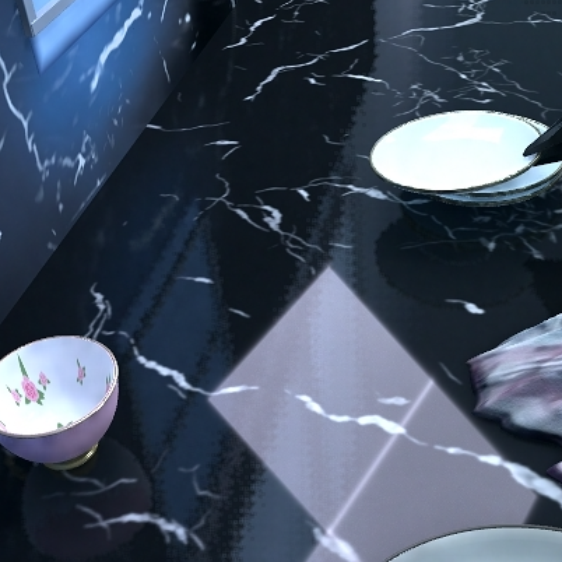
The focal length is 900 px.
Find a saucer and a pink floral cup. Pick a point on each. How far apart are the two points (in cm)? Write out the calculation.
Saucer: at (463, 161), depth: about 77.1 cm
Pink floral cup: at (25, 407), depth: about 62.7 cm
Difference in the image plane: about 39.2 cm
Depth difference = 77.1 - 62.7 = 14.4 cm
Distance = sqrt(difference in the image plane^2 + depth difference^2) = sqrt(39.2^2 + 14.4^2) = 41.8 cm
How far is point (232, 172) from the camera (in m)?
0.903
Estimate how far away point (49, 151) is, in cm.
81.5
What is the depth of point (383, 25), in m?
1.154
